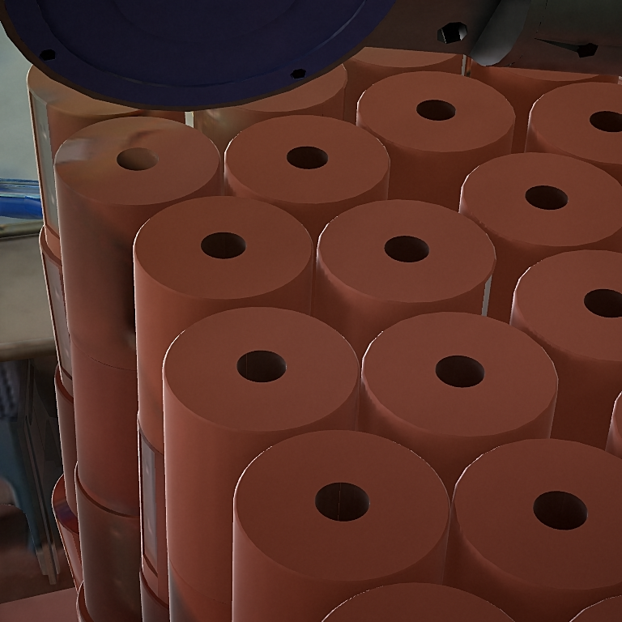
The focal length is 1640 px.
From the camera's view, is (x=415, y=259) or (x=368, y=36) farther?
(x=415, y=259)

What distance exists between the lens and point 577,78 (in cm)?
84.2

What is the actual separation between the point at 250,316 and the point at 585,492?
161 millimetres

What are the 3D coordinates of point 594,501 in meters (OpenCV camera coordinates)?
(0.104, 0.070, 0.599)

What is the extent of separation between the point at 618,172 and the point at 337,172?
135mm

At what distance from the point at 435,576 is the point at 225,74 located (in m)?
0.265

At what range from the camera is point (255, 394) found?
25.21 inches

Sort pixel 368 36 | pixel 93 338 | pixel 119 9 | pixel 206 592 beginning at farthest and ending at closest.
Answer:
pixel 93 338 → pixel 206 592 → pixel 368 36 → pixel 119 9

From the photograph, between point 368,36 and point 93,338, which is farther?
point 93,338

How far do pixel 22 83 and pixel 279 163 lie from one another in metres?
0.589

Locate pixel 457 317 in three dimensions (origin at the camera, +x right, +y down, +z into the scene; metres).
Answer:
(0.061, 0.003, 0.682)

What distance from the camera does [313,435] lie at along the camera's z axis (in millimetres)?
621

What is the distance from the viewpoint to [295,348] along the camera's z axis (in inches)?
26.12

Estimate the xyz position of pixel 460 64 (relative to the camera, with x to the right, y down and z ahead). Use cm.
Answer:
(7.9, -13.0, 86.3)

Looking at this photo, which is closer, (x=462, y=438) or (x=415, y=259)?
(x=462, y=438)

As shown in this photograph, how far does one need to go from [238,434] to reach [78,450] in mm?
266

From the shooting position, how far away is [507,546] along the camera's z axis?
58.0 centimetres

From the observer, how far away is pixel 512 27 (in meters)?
0.370

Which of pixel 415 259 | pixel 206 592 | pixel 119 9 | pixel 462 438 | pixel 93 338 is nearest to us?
pixel 119 9

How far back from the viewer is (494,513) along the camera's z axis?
23.31 inches

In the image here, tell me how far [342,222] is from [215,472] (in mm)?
147

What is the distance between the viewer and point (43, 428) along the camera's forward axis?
1832mm

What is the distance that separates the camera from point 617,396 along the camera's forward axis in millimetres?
673
